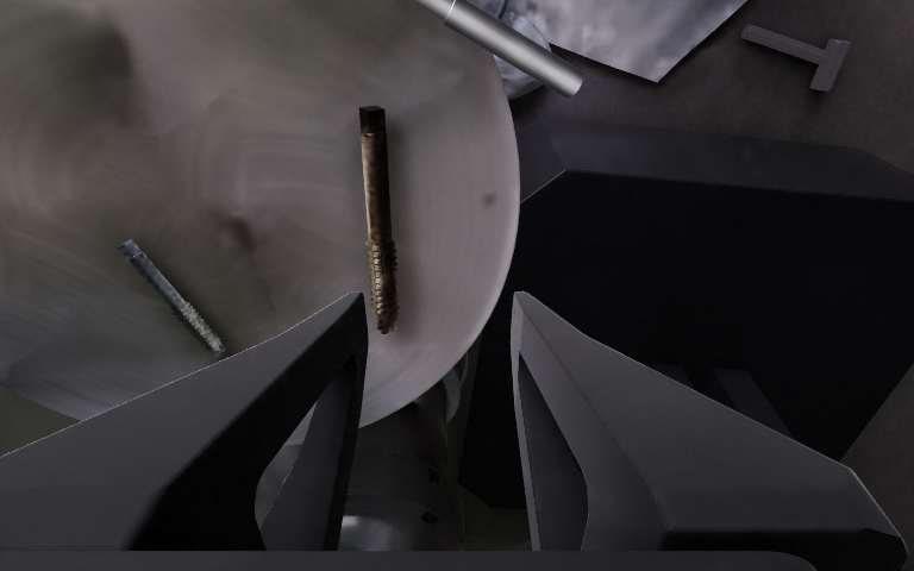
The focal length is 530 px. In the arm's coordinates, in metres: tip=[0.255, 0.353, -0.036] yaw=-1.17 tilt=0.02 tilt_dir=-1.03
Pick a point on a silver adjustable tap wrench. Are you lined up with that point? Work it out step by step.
Silver adjustable tap wrench: pixel (471, 20)
Spot straight below the gripper: (441, 203)
Offset right in the image ≈ 0.009 m
Offset up in the image ≈ 0.054 m
Image right, in the arm's axes = (cos(yaw), sin(yaw)) = (cos(-1.17), sin(-1.17)) = (0.390, -0.921)
Image up, in the arm's axes = (-sin(yaw), cos(yaw)) = (0.921, 0.390)
Move = offset right · image right + offset up · image up = 0.009 · (0.390, -0.921) + 0.054 · (0.921, 0.390) = (0.053, 0.013) m
New position = tip + move = (0.255, 0.353) + (0.053, 0.013) = (0.308, 0.366) m
Distance to move = √(0.053² + 0.013²) = 0.055 m
Lined up (within 0.02 m)? 0.055 ≥ 0.02, so no
